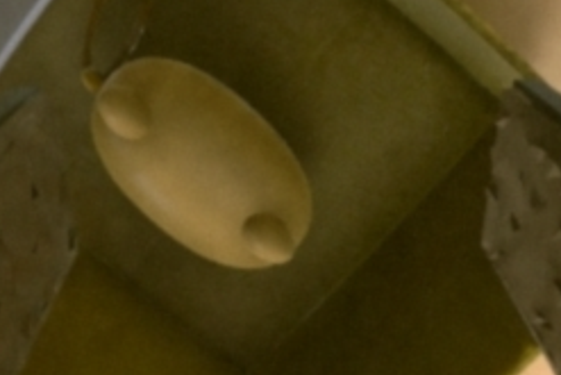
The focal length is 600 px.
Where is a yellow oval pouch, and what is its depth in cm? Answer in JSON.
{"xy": [173, 157], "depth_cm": 13.3}
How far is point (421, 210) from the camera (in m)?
0.19
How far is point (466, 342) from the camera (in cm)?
13.8
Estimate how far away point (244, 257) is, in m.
0.14
